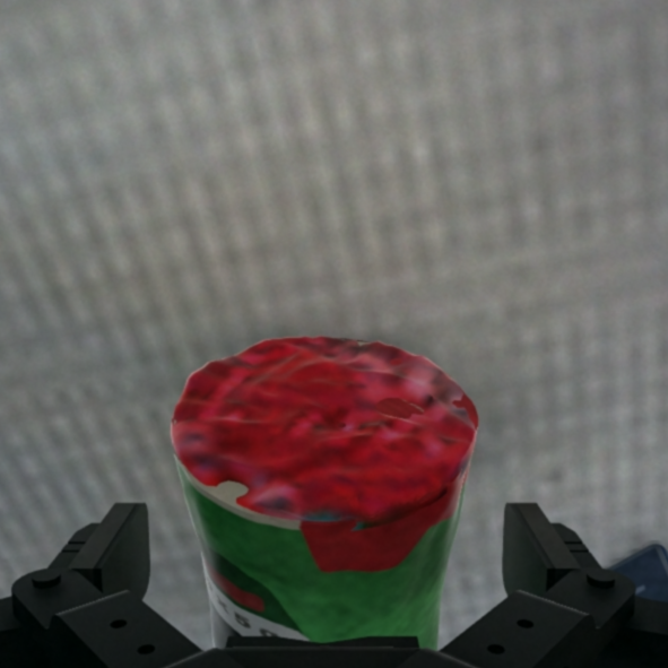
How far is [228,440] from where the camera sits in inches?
6.73

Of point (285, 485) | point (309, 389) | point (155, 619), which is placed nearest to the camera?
point (155, 619)

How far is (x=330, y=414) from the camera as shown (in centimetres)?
18.0

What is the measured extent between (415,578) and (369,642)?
5.2 cm

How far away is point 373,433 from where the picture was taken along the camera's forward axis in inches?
6.76

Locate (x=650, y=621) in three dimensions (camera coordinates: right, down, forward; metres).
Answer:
(0.056, 0.051, 0.137)

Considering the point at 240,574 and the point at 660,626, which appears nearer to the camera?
the point at 660,626

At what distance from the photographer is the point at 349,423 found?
0.587 ft

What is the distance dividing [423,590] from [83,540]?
3.08 inches

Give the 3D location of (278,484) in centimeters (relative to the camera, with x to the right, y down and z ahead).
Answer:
(-1.1, 3.1, 15.9)

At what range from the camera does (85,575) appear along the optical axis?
0.488 ft

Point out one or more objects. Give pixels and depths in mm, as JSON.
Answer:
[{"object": "green chips can", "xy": [285, 544], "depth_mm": 157}]

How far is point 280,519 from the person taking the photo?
0.153 meters

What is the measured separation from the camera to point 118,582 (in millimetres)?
160

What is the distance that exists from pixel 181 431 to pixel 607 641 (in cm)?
9.5

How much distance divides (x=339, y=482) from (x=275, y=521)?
0.016m

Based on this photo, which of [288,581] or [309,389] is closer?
[288,581]

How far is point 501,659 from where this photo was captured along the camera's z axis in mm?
108
